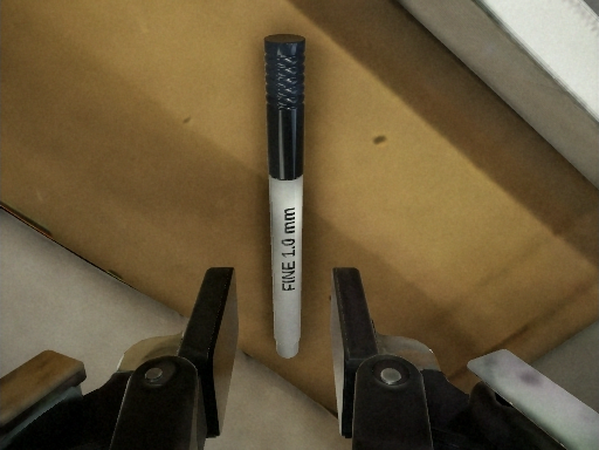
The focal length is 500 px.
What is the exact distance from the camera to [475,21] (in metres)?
0.098

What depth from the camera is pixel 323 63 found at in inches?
6.20

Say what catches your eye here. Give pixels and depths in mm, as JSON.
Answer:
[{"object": "marker", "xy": [282, 294], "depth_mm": 194}]

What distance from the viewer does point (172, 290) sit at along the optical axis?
214 millimetres

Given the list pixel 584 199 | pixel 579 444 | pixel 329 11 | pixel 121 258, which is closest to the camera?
pixel 579 444

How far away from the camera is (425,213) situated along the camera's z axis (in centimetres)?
18.3

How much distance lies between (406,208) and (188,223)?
0.274ft

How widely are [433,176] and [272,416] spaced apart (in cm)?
12.0

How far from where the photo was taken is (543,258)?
0.183 m

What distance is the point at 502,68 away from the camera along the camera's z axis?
11.7cm

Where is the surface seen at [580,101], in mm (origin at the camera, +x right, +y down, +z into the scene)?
(53, -23, 93)

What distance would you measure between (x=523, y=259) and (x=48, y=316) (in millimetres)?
172

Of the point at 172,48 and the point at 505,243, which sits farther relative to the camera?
the point at 505,243

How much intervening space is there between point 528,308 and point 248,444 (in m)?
0.120

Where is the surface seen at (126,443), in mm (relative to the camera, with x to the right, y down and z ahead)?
(-25, 32, 72)

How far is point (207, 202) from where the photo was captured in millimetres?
188

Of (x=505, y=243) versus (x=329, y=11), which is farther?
(x=505, y=243)

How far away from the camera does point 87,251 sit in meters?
0.205
